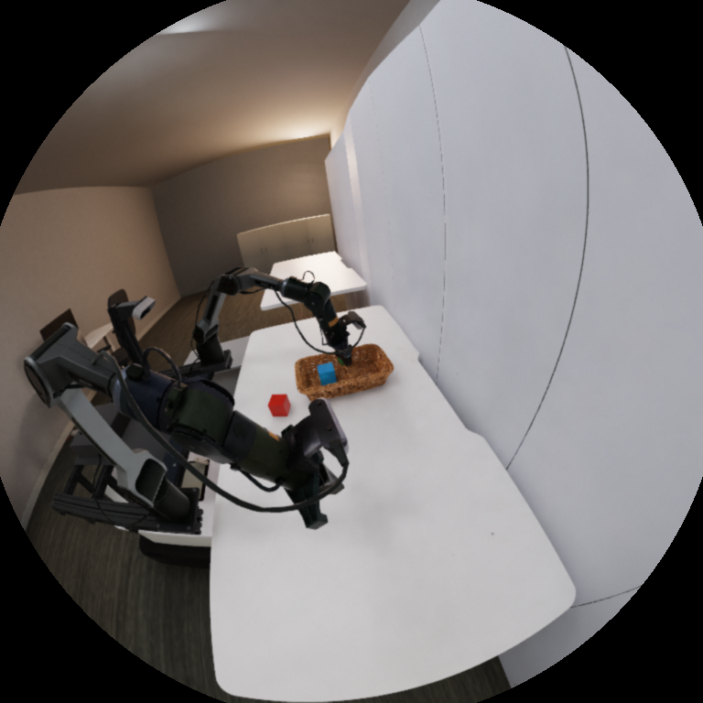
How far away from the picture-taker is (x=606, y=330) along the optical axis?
0.216 metres

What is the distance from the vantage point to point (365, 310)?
1.293 m

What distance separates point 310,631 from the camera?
25.3 centimetres

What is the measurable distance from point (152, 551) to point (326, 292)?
1460mm

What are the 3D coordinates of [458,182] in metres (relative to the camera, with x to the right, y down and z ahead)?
(0.240, -0.381, 0.458)

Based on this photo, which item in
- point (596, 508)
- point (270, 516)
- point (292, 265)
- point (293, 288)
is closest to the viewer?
point (596, 508)

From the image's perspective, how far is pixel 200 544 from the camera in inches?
29.96

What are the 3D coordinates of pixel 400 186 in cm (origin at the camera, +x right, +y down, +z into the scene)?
(15.9, -53.7, 70.6)

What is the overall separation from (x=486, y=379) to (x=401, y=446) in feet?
0.869

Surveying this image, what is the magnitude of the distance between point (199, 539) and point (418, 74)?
174.0 cm

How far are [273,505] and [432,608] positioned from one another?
1.313 feet

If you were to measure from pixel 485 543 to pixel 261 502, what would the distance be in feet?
1.620

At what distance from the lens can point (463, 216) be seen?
19.17 inches

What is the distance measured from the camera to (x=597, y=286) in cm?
21.7

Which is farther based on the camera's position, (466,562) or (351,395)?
(351,395)

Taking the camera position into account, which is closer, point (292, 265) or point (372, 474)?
point (372, 474)

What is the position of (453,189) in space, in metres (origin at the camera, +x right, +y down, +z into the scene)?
(0.237, -0.378, 0.483)

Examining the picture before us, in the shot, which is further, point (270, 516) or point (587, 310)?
point (270, 516)

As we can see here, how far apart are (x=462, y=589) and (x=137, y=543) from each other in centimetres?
177.9

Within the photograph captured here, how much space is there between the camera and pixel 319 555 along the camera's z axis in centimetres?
39.1

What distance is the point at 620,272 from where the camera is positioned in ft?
0.573

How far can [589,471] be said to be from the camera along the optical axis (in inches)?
9.81

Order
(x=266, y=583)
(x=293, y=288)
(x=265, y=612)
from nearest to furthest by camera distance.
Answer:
1. (x=265, y=612)
2. (x=266, y=583)
3. (x=293, y=288)
